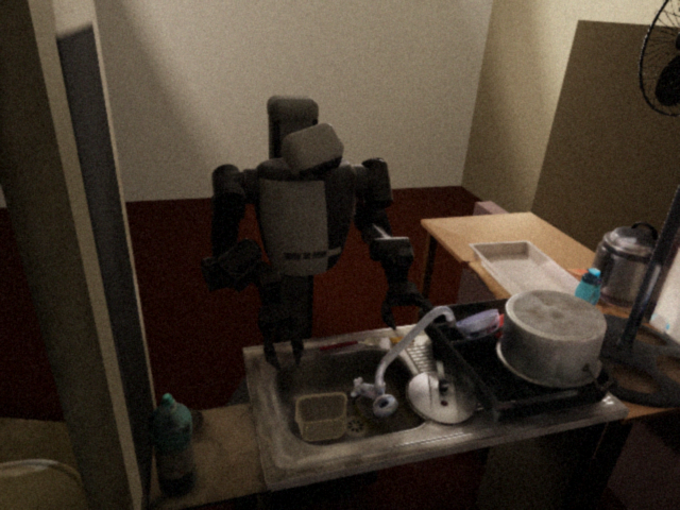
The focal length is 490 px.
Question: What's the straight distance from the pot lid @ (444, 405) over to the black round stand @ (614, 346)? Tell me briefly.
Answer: 71 cm or so.

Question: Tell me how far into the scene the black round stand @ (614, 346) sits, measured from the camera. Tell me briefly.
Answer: About 163 cm.

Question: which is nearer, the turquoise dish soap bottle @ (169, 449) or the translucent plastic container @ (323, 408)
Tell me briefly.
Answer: The turquoise dish soap bottle is closer to the camera.

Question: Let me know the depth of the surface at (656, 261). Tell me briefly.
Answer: Around 146 cm.

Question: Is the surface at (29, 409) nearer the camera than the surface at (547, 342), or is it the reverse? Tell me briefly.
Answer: The surface at (547, 342) is closer.

